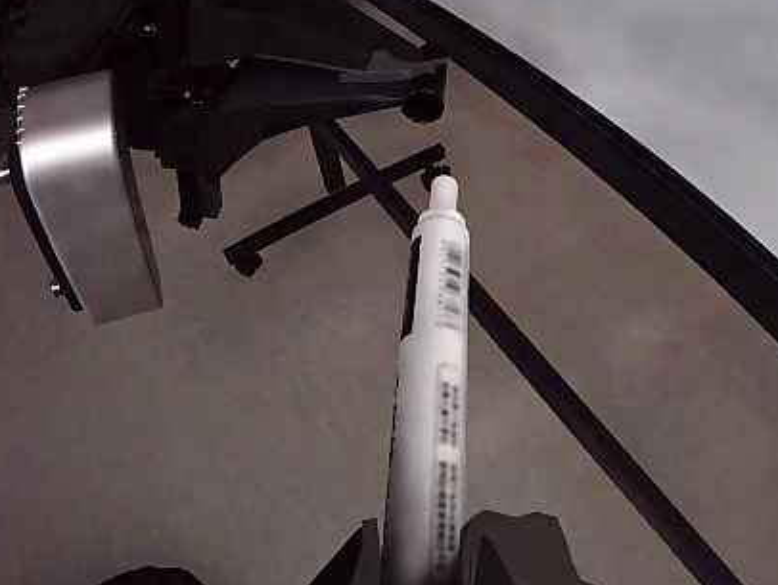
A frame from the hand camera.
Q1. End effector frame, image vertical: up or down toward the black marker cap @ (x=430, y=98)?
A1. up

Q2. Advance the TCP 20 cm along its approach direction: would it remain short of the black marker cap @ (x=430, y=98)?
A2. No

